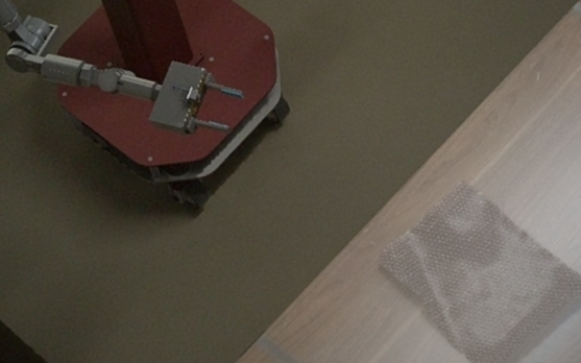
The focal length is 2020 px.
Depth reading at the surface at (31, 118)?
A: 22.68 m
B: 45.52 m
C: 5.63 m
D: 11.30 m
C
Ranking the surface at (195, 74) and the surface at (180, 328) by distance from the camera, which comes out farther?
A: the surface at (195, 74)
B: the surface at (180, 328)
B
Estimate depth: the bubble wrap sheet at (462, 235).
A: 3.05 m
B: 2.14 m
C: 4.35 m
D: 1.51 m
C
Work out how far the surface at (30, 270) is from the camera's viewpoint.
A: 3.25 m
B: 5.41 m
B
